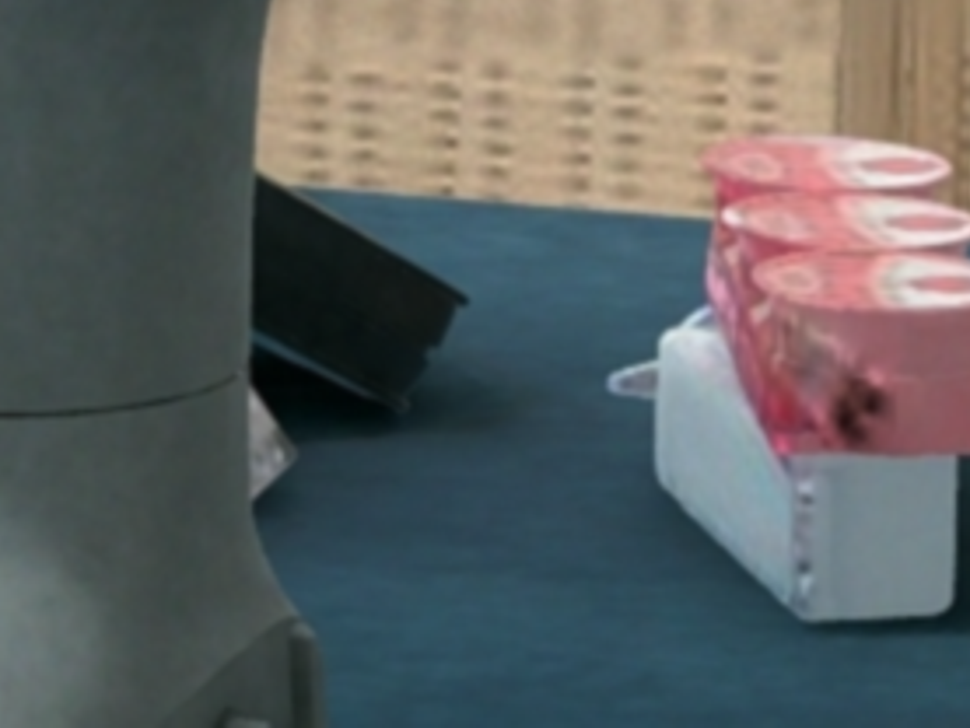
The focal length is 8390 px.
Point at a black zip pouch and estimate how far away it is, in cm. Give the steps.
Location: (306, 271)
Endpoints: (292, 359), (363, 233)
Span in pixels = √((363 − 292)² + (359 − 233)²) = 145 px
True span ≈ 4.3 cm
Depth = focal length × true span / span in pixels = 8390 × 4.3 / 145 = 248.8 cm
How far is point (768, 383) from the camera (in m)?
2.220
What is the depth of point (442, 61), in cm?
350.6
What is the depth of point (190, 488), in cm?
185.6
